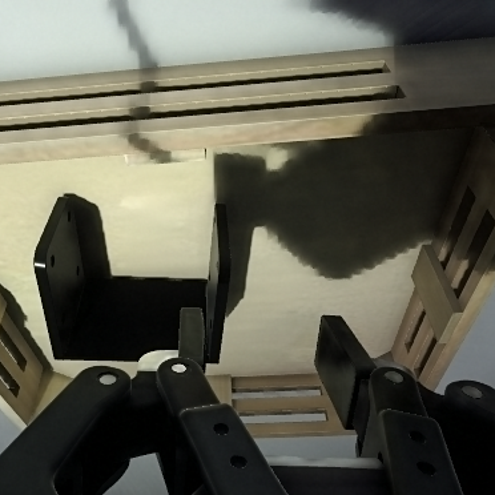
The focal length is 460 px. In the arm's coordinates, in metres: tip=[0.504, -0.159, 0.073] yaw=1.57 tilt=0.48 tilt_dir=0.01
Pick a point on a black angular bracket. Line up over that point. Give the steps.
Black angular bracket: pixel (85, 331)
Spot straight below the gripper: (241, 168)
Gap right in the picture ≈ -0.081 m
Gap up in the picture ≈ -0.082 m
Picture right, in the arm's axes = (cos(yaw), sin(yaw)) = (cos(1.57), sin(1.57)) = (0.001, 1.000)
Picture up, in the arm's axes = (-sin(yaw), cos(yaw)) = (-1.000, 0.001)
Move = gap right × picture right + gap up × picture up = -0.081 × (0.001, 1.000) + (-0.082) × (-1.000, 0.001) = (0.082, -0.081) m
New position = tip + move = (0.504, -0.159) + (0.082, -0.081) = (0.586, -0.240) m
Distance to move = √(0.082² + (-0.081)²) = 0.115 m
Lined up already (within 0.02 m)? 0.115 ≥ 0.02, so no
